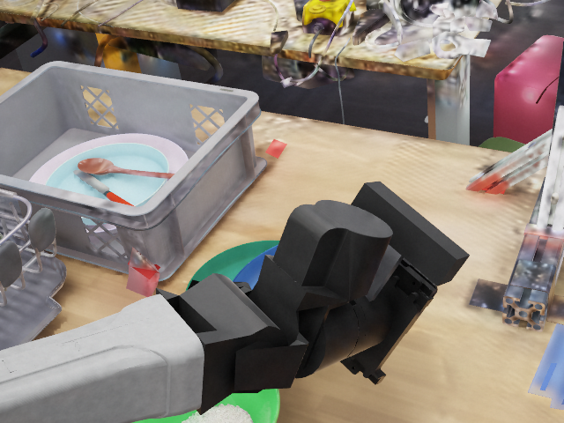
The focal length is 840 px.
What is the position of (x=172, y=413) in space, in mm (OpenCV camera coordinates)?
(-68, 125, 521)

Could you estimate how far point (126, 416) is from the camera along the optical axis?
0.508m

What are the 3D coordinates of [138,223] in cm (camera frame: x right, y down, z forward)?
(-17.3, 1.4, 101.7)

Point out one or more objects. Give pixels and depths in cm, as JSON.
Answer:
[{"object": "brown wooden spoon", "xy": [101, 166], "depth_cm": 127.9}]

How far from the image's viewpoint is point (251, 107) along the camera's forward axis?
1.157 m

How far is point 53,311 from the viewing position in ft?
3.367

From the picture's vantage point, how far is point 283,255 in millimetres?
570

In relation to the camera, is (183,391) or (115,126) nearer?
(183,391)

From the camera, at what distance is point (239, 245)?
1.076 metres

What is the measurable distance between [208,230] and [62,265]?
195mm

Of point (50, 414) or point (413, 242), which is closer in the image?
point (50, 414)

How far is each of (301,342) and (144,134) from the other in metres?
0.826

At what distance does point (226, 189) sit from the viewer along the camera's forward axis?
1.177 m

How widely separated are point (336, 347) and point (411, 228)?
102 mm

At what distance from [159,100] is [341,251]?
0.769 metres

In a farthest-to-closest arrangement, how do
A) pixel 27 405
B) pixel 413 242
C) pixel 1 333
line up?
pixel 1 333, pixel 413 242, pixel 27 405

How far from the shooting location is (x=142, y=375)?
49.9 cm

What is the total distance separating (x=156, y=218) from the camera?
102.0 cm
